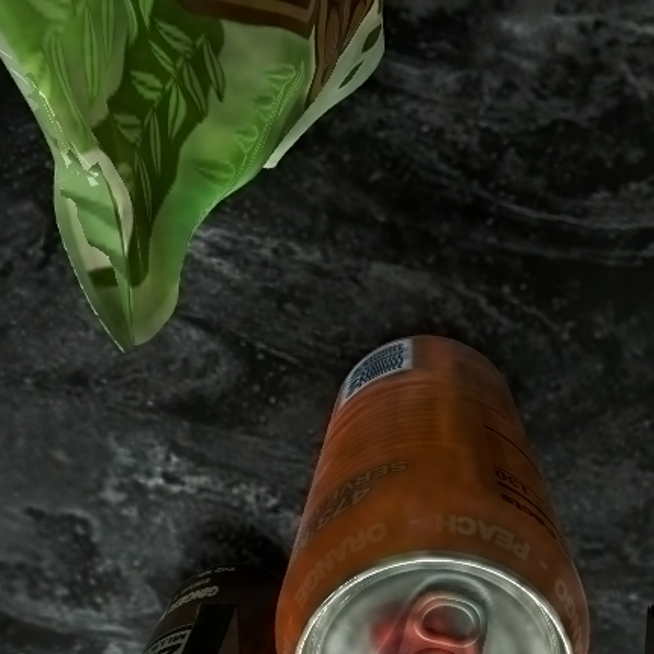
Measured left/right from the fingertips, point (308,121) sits 3.9 cm left.
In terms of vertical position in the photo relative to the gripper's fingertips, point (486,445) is further up.
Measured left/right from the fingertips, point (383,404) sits 1.4 cm left.
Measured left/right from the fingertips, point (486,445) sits 1.1 cm right.
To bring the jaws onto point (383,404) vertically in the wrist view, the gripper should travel 3.4 cm up.
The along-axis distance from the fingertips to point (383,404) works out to 4.6 cm.
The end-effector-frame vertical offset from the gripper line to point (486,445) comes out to 3.3 cm up.
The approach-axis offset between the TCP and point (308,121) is 10.1 cm.
